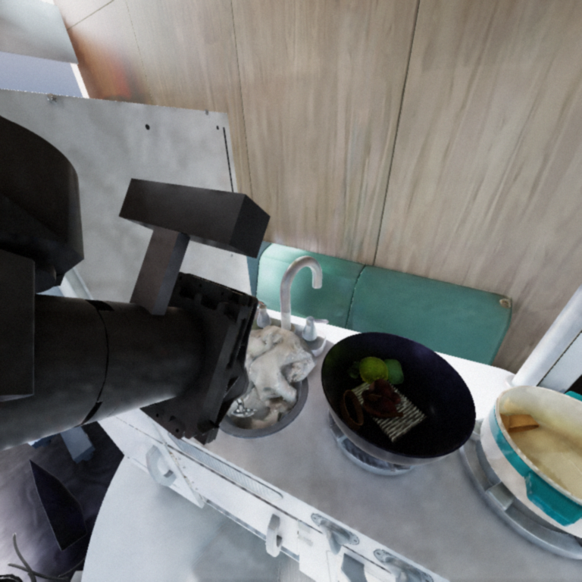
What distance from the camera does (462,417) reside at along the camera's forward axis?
273 millimetres

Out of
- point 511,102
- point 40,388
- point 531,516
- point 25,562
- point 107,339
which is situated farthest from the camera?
point 25,562

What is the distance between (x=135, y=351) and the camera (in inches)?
4.27

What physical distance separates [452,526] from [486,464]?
0.299 feet

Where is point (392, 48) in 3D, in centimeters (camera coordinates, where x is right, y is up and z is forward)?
(45.2, 107.3, 107.4)

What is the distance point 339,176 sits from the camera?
1.46 m

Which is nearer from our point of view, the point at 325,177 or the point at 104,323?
the point at 104,323

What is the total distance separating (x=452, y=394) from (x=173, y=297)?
33.6 centimetres

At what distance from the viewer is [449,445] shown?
26.0 centimetres

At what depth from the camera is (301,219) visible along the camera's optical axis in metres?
1.74

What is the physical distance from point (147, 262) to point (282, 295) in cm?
30.3

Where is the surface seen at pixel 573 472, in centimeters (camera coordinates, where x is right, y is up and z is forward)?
(30.6, -19.6, 26.2)

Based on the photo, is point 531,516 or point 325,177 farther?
point 325,177

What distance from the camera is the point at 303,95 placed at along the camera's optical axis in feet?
4.47

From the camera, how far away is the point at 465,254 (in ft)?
4.19

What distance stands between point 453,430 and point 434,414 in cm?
3.6

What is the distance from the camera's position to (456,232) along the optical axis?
1254 mm
